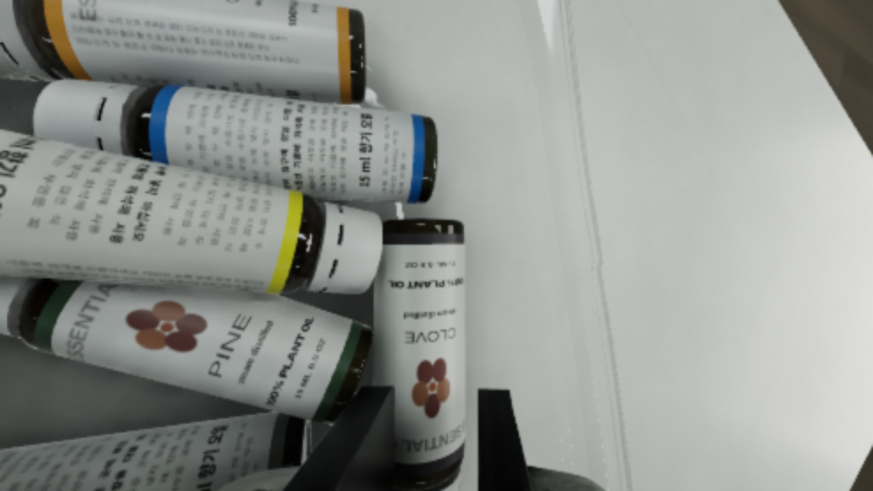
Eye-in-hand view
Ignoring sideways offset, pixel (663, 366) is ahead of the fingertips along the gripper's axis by 6 centimeters.
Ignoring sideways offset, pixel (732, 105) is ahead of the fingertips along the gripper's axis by 7 centimeters.
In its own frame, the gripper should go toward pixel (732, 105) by 12 centimeters to the right and 10 centimeters up.
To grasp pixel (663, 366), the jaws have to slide right.
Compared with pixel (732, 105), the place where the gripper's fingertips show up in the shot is lower.
